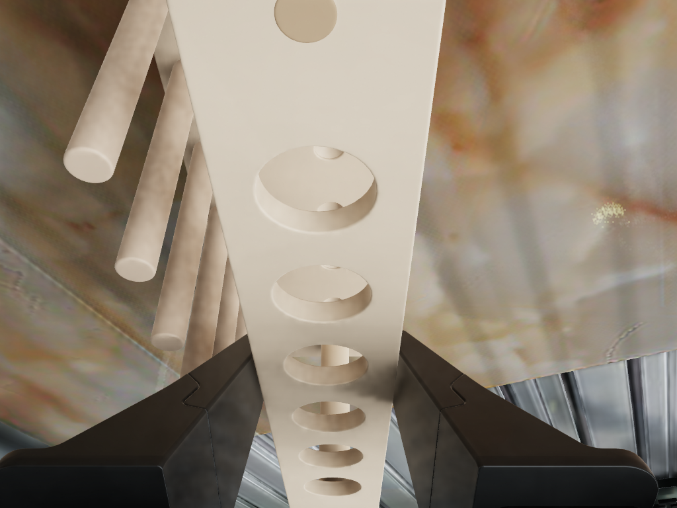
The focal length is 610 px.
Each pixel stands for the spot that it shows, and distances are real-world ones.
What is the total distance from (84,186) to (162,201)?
5.47 inches

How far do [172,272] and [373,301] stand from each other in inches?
2.37

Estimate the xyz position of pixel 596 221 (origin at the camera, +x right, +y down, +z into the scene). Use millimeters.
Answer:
(115, -15, 270)

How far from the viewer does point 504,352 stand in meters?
0.361

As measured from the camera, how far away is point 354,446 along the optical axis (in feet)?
0.593

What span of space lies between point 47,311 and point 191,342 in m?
0.189

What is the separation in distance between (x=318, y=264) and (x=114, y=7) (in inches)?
5.18

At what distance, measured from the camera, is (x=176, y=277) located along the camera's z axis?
155mm

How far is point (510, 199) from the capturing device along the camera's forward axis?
0.851 feet

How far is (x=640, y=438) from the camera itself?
494 mm

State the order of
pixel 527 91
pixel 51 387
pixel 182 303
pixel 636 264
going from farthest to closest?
pixel 51 387
pixel 636 264
pixel 527 91
pixel 182 303

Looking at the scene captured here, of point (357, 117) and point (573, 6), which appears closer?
point (357, 117)

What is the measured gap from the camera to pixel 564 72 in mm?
210

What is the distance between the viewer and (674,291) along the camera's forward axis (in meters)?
0.312

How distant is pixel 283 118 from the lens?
0.086 meters

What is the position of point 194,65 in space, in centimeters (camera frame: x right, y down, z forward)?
(-1.9, -2.5, 8.0)

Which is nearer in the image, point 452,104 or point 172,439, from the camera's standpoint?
point 172,439
